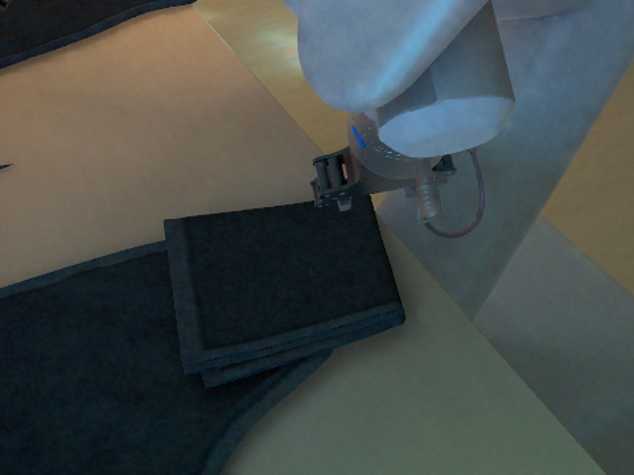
- Tell which is farther away: point (381, 160) or point (155, 164).
- point (155, 164)
- I'd like the distance from the camera to the folded black towel seen at (252, 273).
- 0.627 meters
- Where along the depth axis is point (167, 160), counting from the camera?
- 0.784 meters
- depth of point (510, 168)
- 0.974 meters
